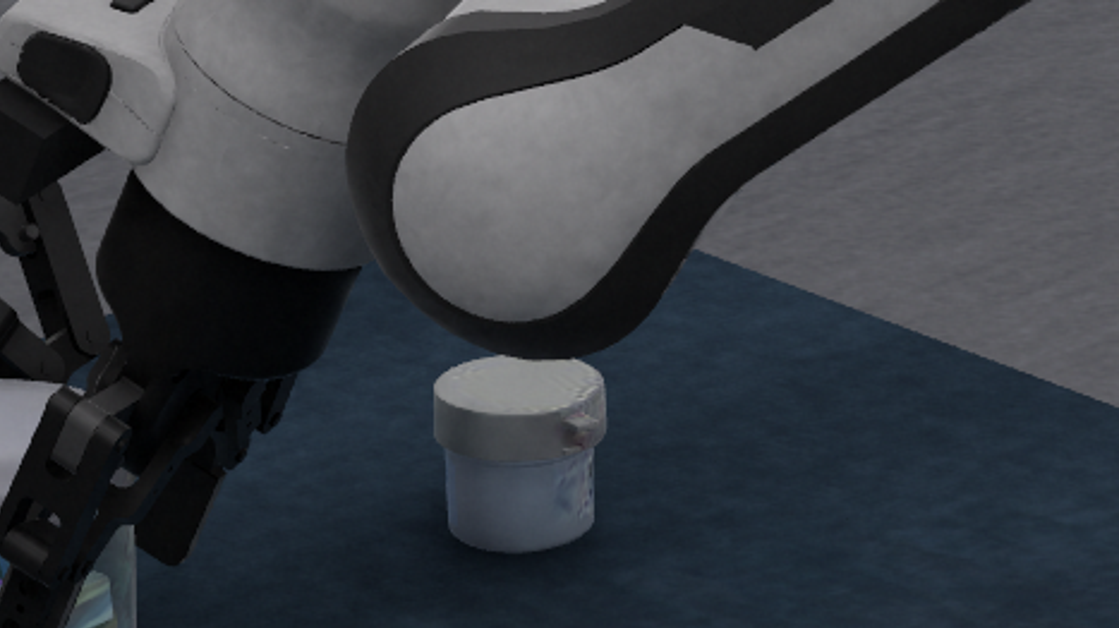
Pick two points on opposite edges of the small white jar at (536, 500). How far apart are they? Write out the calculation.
Real span: about 4.7 cm
Edge pixels: (448, 500), (593, 500)
Span in pixels = 593 - 448 = 145 px
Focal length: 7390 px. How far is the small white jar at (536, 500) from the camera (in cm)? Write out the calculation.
Distance = focal length * real span / span in pixels = 7390 * 4.7 / 145 = 239.5 cm
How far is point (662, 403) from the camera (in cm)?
248.7
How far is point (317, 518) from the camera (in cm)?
240.7
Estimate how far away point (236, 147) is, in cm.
214.8
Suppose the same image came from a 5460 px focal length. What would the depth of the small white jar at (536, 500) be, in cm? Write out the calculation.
Distance = focal length * real span / span in pixels = 5460 * 4.7 / 145 = 177.0 cm
